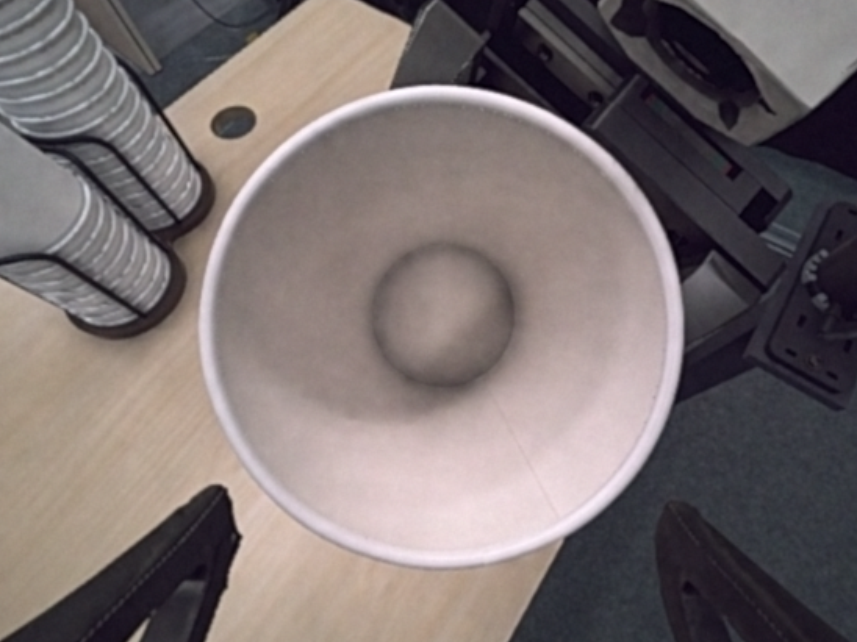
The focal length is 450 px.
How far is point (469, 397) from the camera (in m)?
0.168
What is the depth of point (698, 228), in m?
0.122
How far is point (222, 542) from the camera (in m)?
0.092
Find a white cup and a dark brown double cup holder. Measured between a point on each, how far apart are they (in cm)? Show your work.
White cup: pixel (418, 321), depth: about 18.4 cm
Dark brown double cup holder: pixel (166, 303), depth: about 41.3 cm
Difference across the image: about 24.2 cm
Depth difference = 41.3 - 18.4 = 22.9 cm
Total distance = sqrt(difference across the image^2 + depth difference^2) = sqrt(24.2^2 + 22.9^2) = 33.3 cm
